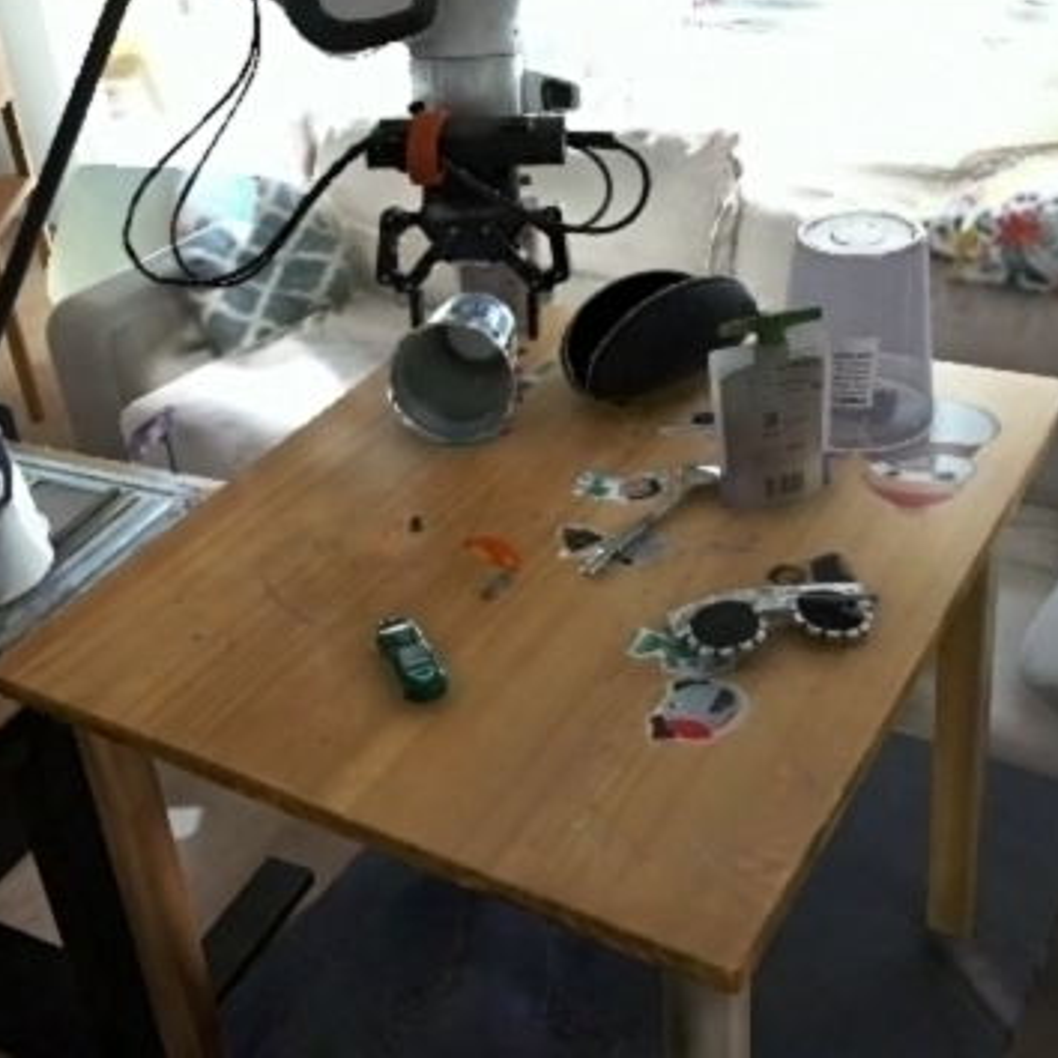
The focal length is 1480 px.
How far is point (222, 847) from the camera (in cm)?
210.3
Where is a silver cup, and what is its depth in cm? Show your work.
Pixel: (467, 342)
Edges: (451, 298), (451, 445)
Apparent size = 445 - 298 = 147 px
Real size ≈ 11.5 cm
Distance = focal length * real size / apparent size = 1480 * 11.5 / 147 = 115.8 cm
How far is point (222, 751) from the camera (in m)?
0.835
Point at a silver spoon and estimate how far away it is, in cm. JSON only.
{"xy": [712, 467], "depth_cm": 99.6}
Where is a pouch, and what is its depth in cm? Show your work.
Pixel: (751, 398)
Edges: (769, 310), (769, 511)
Apparent size = 511 - 310 = 201 px
Real size ≈ 13.4 cm
Distance = focal length * real size / apparent size = 1480 * 13.4 / 201 = 98.7 cm
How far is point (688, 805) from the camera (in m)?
0.749
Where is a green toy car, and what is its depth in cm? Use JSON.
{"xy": [407, 656], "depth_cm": 86.0}
